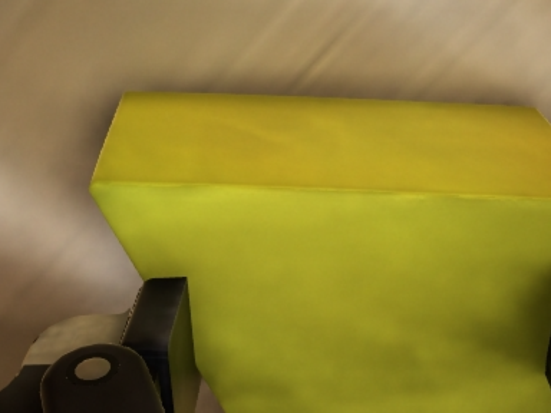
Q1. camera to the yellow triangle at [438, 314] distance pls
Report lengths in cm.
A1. 11.4 centimetres

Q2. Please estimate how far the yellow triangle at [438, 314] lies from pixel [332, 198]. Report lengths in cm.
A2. 2.6 centimetres

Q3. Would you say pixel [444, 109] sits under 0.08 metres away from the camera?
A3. No

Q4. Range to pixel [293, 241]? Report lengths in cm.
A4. 10.7 centimetres

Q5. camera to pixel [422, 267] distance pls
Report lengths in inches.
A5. 4.3 inches

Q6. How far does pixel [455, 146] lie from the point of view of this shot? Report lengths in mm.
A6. 119 millimetres

